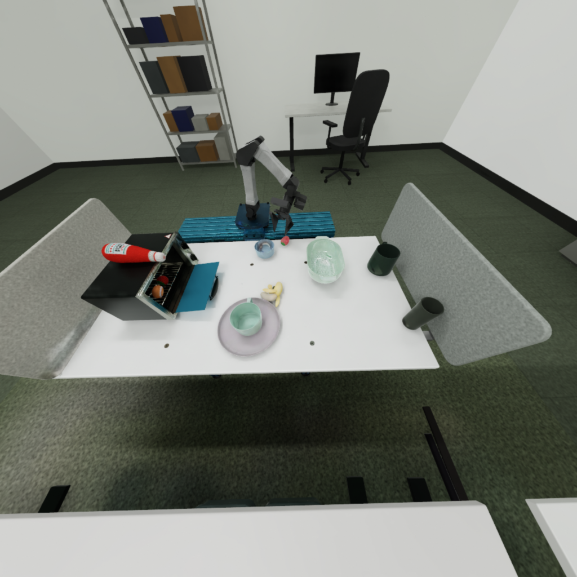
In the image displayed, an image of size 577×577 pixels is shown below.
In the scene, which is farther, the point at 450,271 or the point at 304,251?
the point at 304,251

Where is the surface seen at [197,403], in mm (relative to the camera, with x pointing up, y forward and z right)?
(-725, 1089, -572)

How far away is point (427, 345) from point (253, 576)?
0.78 m

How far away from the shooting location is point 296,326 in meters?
0.75

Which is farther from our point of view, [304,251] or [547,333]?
[304,251]

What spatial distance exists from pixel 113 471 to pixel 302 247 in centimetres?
159.9

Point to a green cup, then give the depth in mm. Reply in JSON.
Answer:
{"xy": [245, 315], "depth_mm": 781}

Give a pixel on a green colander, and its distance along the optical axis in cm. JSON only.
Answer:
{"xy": [336, 258], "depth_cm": 93.5}

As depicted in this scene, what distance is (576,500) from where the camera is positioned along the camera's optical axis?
357mm

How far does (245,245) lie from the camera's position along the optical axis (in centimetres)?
107.3

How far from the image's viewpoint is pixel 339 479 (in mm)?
878

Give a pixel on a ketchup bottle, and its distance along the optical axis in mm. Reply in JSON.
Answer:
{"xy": [113, 255], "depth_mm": 667}

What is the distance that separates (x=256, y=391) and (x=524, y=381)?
5.579ft

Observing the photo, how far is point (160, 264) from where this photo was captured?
2.346 feet

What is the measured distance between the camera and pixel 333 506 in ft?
1.21

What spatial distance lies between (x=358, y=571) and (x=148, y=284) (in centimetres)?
90.8

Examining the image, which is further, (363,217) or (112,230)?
(363,217)

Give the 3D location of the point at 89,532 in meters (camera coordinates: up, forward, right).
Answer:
(-0.493, 0.350, -0.402)

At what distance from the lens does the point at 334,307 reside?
799mm

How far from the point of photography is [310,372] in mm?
1169
